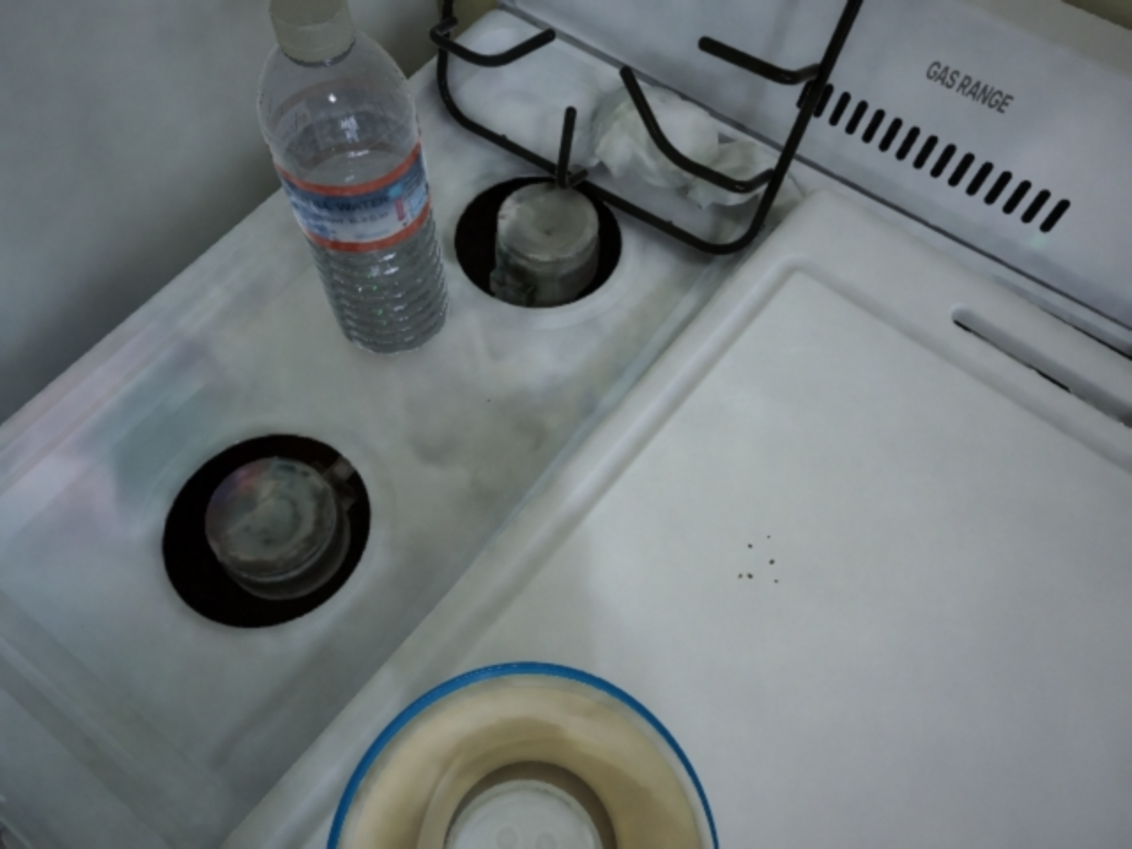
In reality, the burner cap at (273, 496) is 6.1 centimetres wide.
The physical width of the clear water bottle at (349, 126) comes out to 6.1 centimetres.
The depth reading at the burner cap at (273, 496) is 39.4 centimetres.
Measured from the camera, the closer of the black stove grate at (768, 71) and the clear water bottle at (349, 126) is the clear water bottle.
